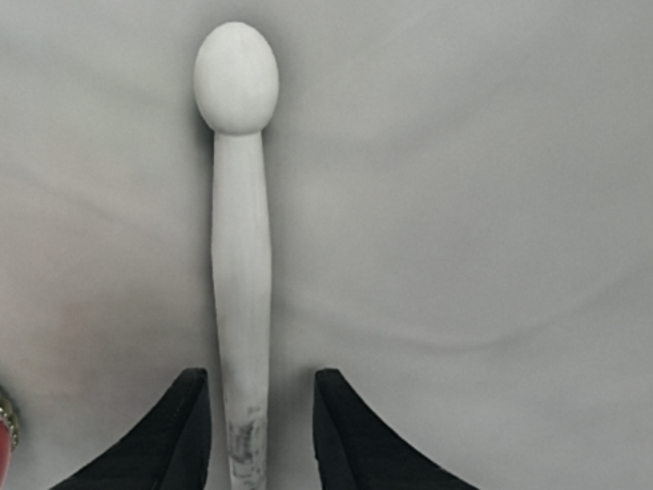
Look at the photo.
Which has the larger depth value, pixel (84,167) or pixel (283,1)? Pixel (84,167).
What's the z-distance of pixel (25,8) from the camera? 3.4 inches.
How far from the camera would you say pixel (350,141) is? 3.7 inches.
